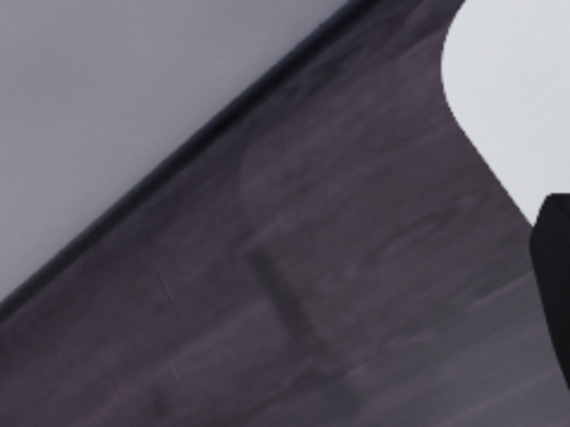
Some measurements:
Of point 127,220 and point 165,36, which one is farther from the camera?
Point 127,220.
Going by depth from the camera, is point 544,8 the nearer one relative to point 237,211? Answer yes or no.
Yes.
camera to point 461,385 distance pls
Approx. 108.3 cm.
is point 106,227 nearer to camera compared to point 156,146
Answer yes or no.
No.
